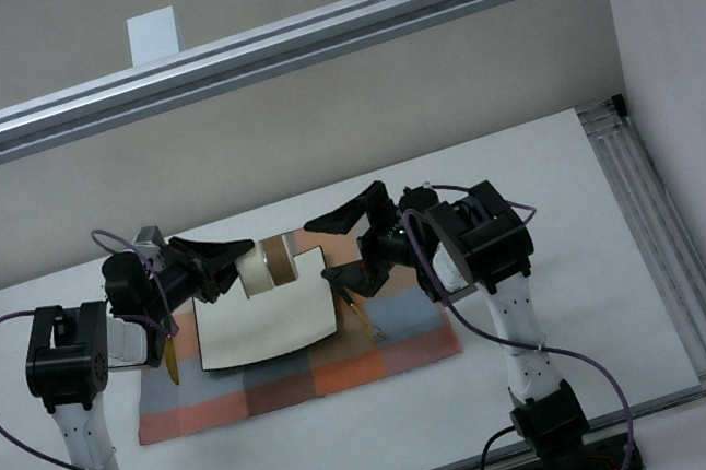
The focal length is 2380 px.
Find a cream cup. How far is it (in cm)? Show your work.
Position in the image: (265, 272)
Opposite edges: (238, 275), (292, 257)
Apparent size = √((292 − 238)² + (275 − 257)²) = 57 px
True size ≈ 8.2 cm
Depth = focal length × true size / apparent size = 2380 × 8.2 / 57 = 342.4 cm
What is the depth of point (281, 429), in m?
3.462
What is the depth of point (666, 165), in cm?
366.9
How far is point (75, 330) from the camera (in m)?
3.122
